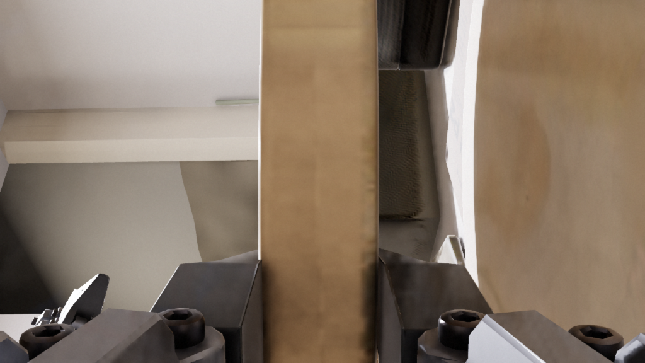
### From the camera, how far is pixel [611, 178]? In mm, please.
145 mm, roughly.

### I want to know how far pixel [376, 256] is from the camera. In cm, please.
11.9 cm from the camera.

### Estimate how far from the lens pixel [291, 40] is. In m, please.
0.119 m, roughly.

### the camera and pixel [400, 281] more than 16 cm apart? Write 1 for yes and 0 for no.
0

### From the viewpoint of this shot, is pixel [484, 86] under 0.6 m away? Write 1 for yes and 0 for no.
1

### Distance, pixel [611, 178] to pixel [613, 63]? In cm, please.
Approximately 2.2 cm.

